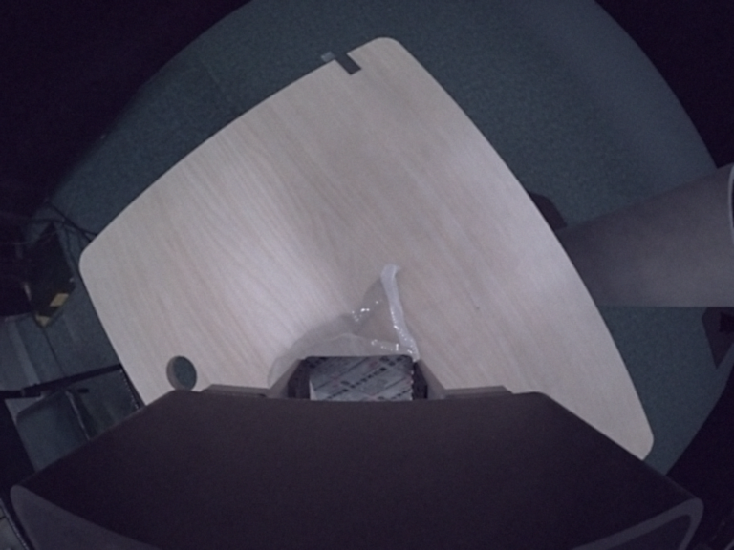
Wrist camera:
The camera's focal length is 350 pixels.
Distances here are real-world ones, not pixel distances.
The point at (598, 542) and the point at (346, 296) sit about 0.386 meters from each other.
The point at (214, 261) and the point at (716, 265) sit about 0.612 meters from each other.
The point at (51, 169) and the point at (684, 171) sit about 2.801 meters from each other.
